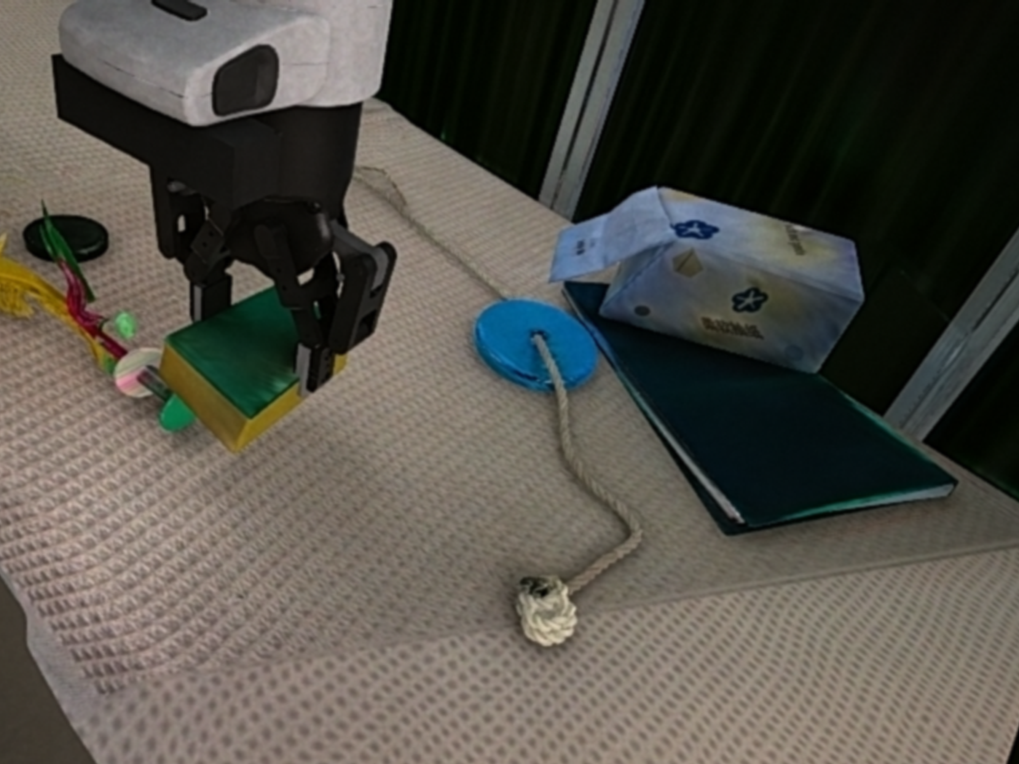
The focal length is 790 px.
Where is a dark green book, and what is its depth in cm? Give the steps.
Pixel: (779, 421)
Endpoints: (561, 293), (849, 513)
Size in the image = sqrt((849 - 561)^2 + (513 - 293)^2) = 362 px
True size: about 30.9 cm
Depth = focal length * true size / size in the image = 790 * 30.9 / 362 = 67.4 cm
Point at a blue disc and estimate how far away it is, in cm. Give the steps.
Pixel: (512, 327)
Endpoints: (475, 325), (594, 365)
Size in the image = sqrt((594 - 475)^2 + (365 - 325)^2) = 126 px
True size: about 10.2 cm
Depth = focal length * true size / size in the image = 790 * 10.2 / 126 = 64.0 cm
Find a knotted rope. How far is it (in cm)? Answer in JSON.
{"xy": [552, 614], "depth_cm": 44.5}
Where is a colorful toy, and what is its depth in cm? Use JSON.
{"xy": [8, 292], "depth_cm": 52.9}
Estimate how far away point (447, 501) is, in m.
0.51
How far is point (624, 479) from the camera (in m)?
0.56
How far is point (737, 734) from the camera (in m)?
0.43
